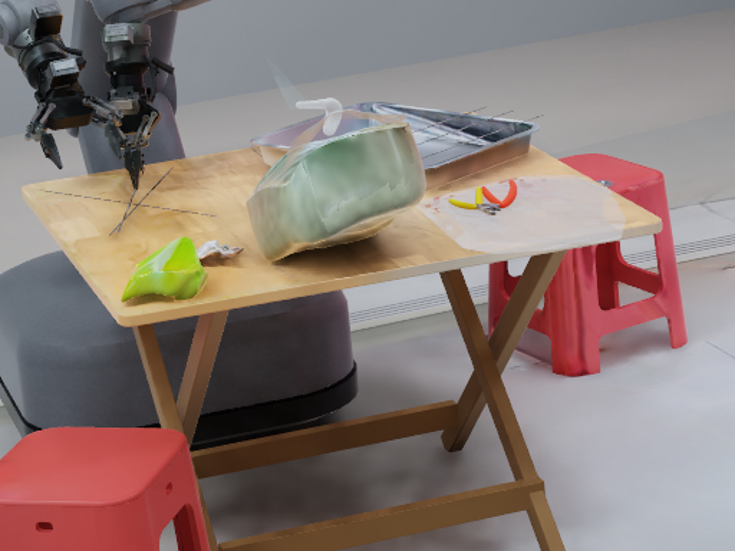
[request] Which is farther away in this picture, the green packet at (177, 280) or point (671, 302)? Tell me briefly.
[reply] point (671, 302)
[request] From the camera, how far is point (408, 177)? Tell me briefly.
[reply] 3.38 m.
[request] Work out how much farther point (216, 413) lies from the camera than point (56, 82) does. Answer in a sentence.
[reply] It's 0.58 m farther away.
